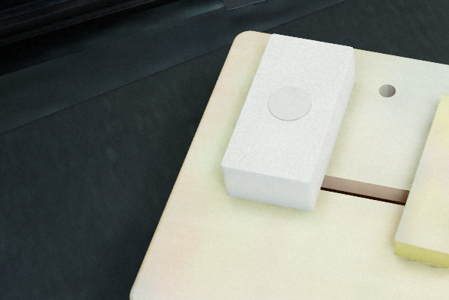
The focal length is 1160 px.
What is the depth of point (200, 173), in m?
0.486
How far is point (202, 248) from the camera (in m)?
0.464
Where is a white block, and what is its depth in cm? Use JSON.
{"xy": [286, 109], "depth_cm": 47.7}
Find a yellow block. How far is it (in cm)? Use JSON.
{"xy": [440, 186], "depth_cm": 46.5}
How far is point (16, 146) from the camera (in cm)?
63.5
